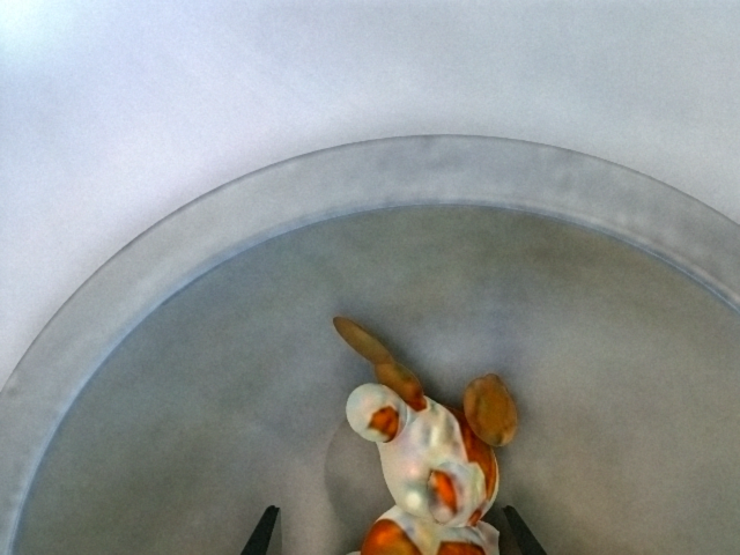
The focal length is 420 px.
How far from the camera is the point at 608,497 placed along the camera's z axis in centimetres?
11.0

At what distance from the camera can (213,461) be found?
0.11 m

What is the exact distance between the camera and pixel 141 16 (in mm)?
67

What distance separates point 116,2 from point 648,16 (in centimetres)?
8.3

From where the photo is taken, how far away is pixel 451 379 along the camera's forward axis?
0.407 ft

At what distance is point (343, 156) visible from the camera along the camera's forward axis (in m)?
0.07

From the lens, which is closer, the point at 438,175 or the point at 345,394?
the point at 438,175

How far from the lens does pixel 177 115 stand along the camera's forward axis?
0.221 feet

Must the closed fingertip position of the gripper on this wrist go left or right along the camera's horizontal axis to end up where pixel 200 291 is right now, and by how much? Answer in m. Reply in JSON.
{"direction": "left", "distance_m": 0.034}

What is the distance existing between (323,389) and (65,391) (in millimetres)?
67

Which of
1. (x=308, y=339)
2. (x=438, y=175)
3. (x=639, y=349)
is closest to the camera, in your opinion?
(x=438, y=175)

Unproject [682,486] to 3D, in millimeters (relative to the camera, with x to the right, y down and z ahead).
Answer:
(71, 47, 96)

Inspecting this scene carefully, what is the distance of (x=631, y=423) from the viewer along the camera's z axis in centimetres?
10.2

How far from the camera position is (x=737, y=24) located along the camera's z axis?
0.07 m

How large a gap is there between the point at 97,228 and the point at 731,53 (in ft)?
0.34

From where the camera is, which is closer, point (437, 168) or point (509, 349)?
point (437, 168)

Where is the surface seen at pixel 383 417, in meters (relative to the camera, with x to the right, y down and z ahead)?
(0.003, 0.033, 0.098)

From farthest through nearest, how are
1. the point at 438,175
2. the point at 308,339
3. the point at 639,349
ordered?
the point at 308,339, the point at 639,349, the point at 438,175

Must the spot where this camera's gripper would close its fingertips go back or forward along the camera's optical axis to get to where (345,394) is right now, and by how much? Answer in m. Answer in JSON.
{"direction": "forward", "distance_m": 0.025}

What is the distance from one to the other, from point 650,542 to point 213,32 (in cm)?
14.3

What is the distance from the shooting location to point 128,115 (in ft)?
0.22

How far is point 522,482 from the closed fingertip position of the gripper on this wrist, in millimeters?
46

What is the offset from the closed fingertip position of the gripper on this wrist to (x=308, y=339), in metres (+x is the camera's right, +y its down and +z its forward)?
(-0.021, -0.042, 0.011)

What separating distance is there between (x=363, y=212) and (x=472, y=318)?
2.20 inches

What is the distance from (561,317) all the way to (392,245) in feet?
0.14

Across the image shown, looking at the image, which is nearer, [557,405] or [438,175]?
[438,175]

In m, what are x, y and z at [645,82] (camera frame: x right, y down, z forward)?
(0.043, -0.030, 0.066)
